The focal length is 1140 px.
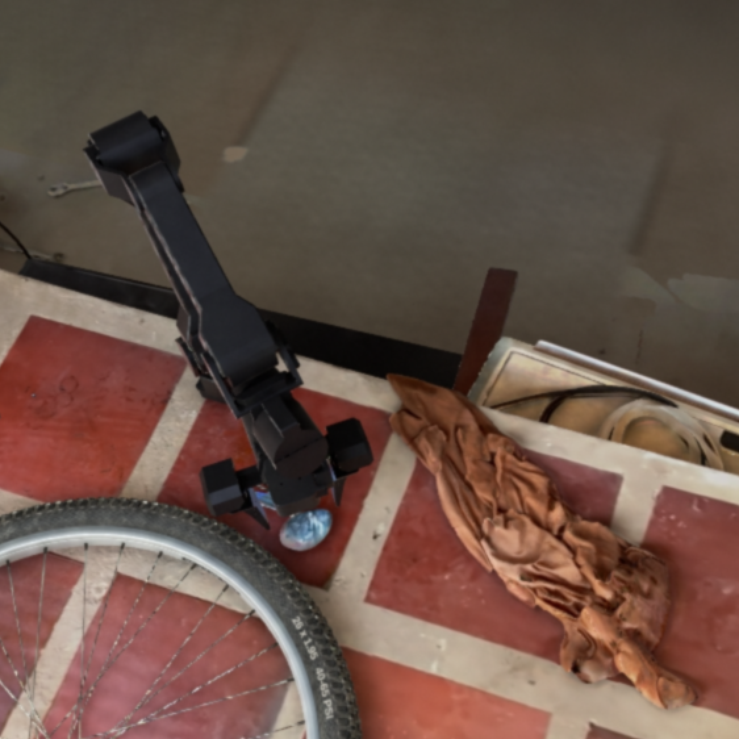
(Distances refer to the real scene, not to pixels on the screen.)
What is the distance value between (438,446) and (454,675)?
272 mm

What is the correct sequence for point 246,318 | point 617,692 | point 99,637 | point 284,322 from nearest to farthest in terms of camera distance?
point 246,318 → point 617,692 → point 99,637 → point 284,322

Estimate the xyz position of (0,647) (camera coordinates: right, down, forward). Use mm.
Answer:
(-423, 319, 1318)

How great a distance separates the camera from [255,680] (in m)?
1.264

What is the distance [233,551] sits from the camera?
4.251 feet

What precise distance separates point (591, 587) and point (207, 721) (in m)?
0.444

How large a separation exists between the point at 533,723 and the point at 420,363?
1.146 meters

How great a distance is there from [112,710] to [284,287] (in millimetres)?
1811

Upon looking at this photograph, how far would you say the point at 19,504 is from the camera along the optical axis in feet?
4.642

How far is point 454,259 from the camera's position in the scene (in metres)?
2.964

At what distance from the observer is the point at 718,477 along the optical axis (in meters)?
1.335

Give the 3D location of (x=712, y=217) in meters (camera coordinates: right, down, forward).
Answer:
(0.887, -0.393, 2.948)

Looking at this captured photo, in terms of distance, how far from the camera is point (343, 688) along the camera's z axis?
3.932 ft

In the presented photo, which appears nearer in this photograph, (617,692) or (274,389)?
(274,389)

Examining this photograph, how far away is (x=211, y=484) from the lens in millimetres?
1235

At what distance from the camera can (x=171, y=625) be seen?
1309 mm

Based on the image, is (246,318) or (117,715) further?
(117,715)
